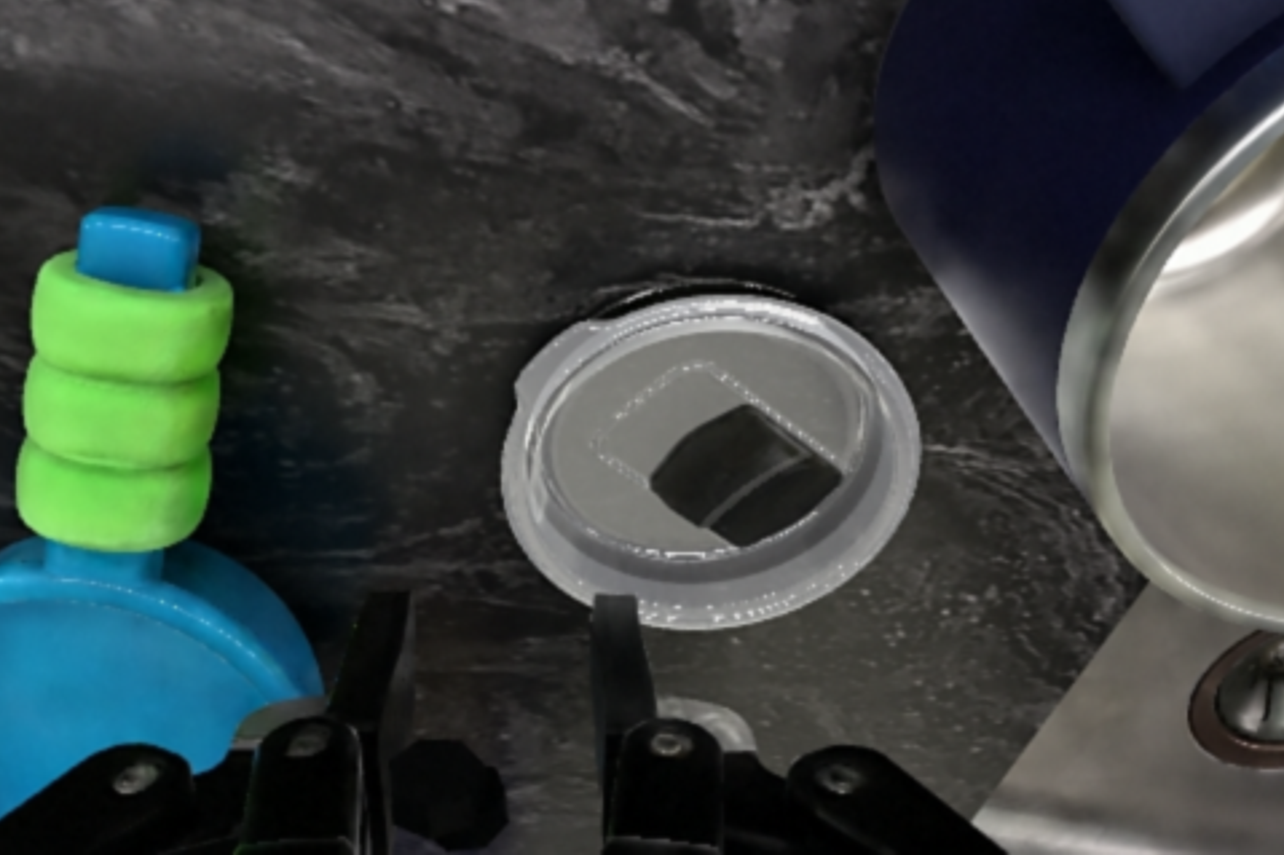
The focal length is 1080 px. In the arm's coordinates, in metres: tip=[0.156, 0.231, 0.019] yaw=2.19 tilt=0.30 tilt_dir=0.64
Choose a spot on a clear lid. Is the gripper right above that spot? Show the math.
Clear lid: at (623, 435)
Where the gripper would land: (509, 375)
Error right in the picture ≈ 0.025 m
Error up in the picture ≈ -0.012 m
Picture right, in the arm's axes = (cos(yaw), sin(yaw)) = (cos(2.19), sin(2.19)) = (-0.580, 0.814)
Picture up, in the arm's axes = (-sin(yaw), cos(yaw)) = (-0.814, -0.580)
Move = error right × picture right + error up × picture up = 0.025 × (-0.580, 0.814) + (-0.012) × (-0.814, -0.580) = (-0.005, 0.027) m
New position = tip + move = (0.156, 0.231) + (-0.005, 0.027) = (0.151, 0.258) m
Distance to move = √((-0.005)² + 0.027²) = 0.027 m
Lined up (within 0.02 m)? 0.027 ≥ 0.02, so no
